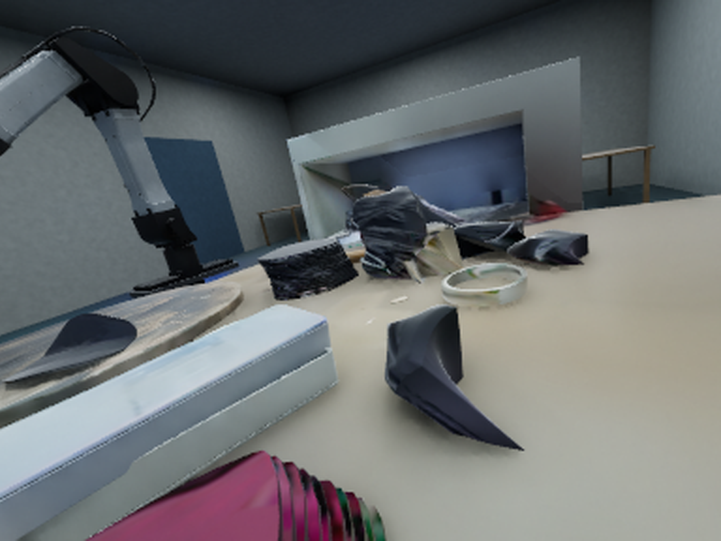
The plastic box at [211, 406]: less than 34cm from camera?
Answer:
yes
Find the real distance, not the image one, between the thin tape roll at [494, 271] and point [367, 444]. Tell me briefly.
Answer:
The real-world distance between the thin tape roll at [494, 271] and point [367, 444] is approximately 25.6cm.
How far back from the lens is the thin tape roll at [494, 271]? Tell me briefly.
Answer:
Measured from the camera, the thin tape roll at [494, 271] is 35.5cm away.
Give the depth of point [138, 215] relative to the camera. Tell me briefly.
Answer:
The distance from the camera to point [138, 215] is 70.5cm.
In this image, is point [275, 536] over 5cm away from the camera?
Answer:
yes
Under 130cm from the camera, point [498, 203]?
Answer:
yes
From where the camera stands, is point [367, 444] or point [534, 136] closer? Tell me briefly.
Answer:
Of point [367, 444] and point [534, 136], the camera is closer to point [367, 444].
Judging from the image, how far is point [138, 215] from the plastic box at [211, 406]? Tell me briefly.
Answer:
Measured in 3D, the distance from point [138, 215] to the plastic box at [211, 406] is 67.5cm.
